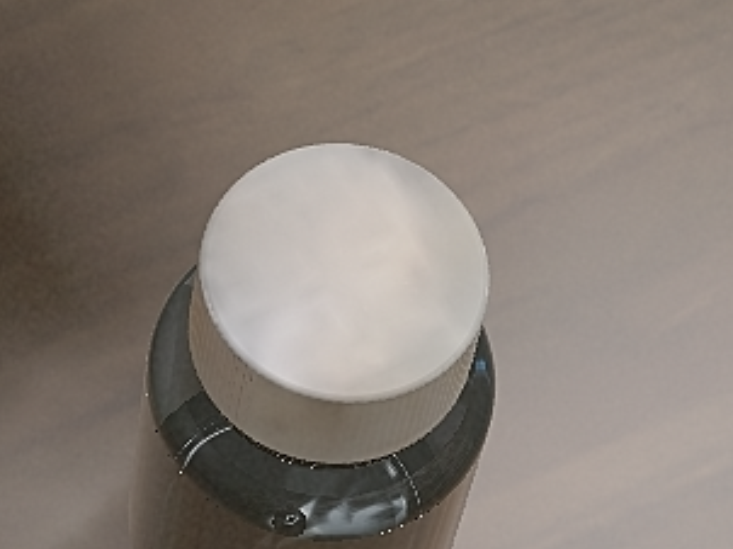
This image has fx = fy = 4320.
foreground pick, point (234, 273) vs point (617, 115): point (234, 273)
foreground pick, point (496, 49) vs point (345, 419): point (345, 419)
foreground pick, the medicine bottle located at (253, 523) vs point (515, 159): the medicine bottle located at (253, 523)
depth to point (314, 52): 25.8 inches
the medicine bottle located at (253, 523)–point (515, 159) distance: 4.2 inches
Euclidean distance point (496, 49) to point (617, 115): 0.8 inches
